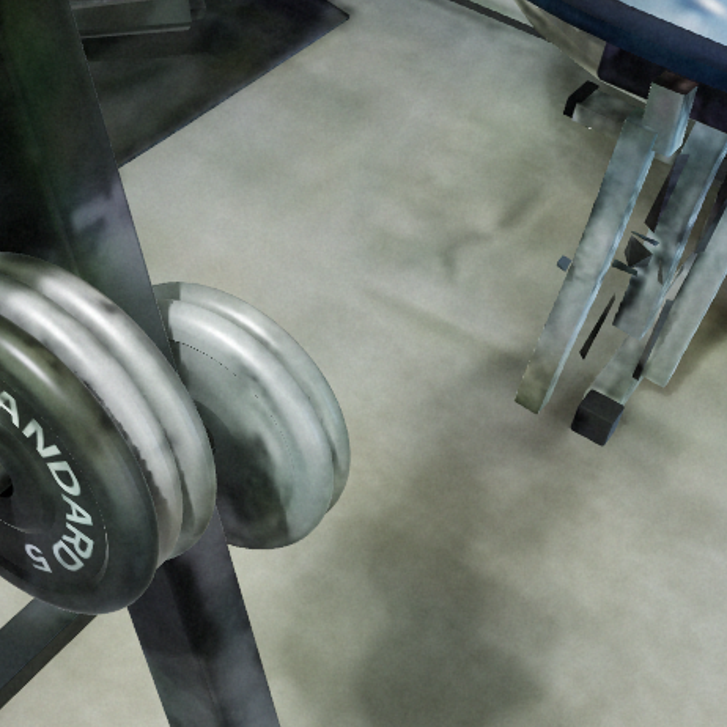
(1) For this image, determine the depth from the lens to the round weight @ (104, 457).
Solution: Along the camera's viewing axis, the round weight @ (104, 457) is 47.3 centimetres out.
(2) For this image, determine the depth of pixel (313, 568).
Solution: Along the camera's viewing axis, pixel (313, 568) is 152.5 centimetres out.
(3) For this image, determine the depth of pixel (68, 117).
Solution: Along the camera's viewing axis, pixel (68, 117) is 49.7 centimetres out.
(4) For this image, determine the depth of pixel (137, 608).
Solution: Along the camera's viewing axis, pixel (137, 608) is 64.7 centimetres out.
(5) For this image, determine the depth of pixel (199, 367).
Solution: Along the camera's viewing axis, pixel (199, 367) is 58.9 centimetres out.
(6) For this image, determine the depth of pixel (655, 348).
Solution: Along the camera's viewing axis, pixel (655, 348) is 178.3 centimetres out.
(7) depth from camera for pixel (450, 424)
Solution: From the lens, pixel (450, 424) is about 174.5 centimetres away.
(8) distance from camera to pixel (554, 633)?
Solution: The image puts pixel (554, 633) at a depth of 151.1 centimetres.
